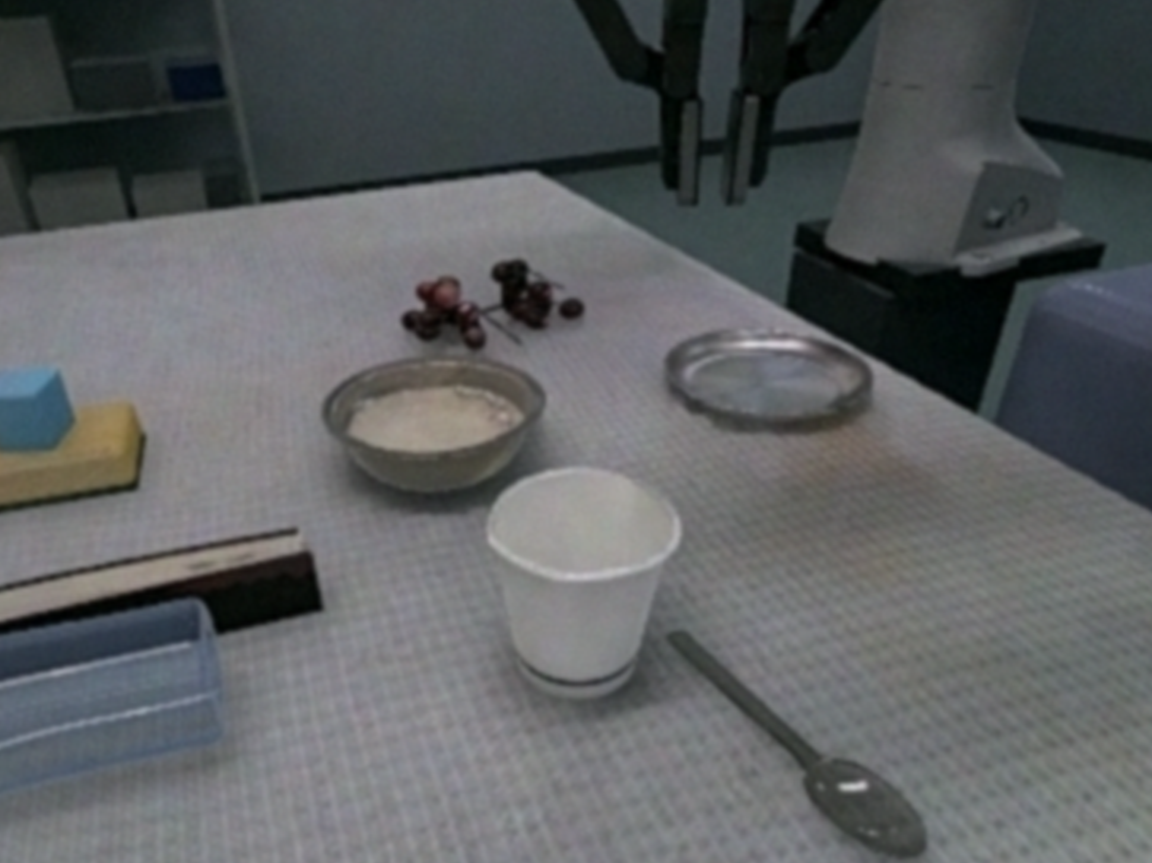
Input: Looking at this photo, is the spoon at (829,785) or the paper cup at (610,556) farther from where the picture was taken?
Output: paper cup
Input: Can u tell how long the paper cup at (610,556) is
[cm] Just the number.
Output: 9.5
Input: Of the steel plate at (775,379) and the yellow sponge at (42,474), which sits deeper in the scene?
Output: steel plate
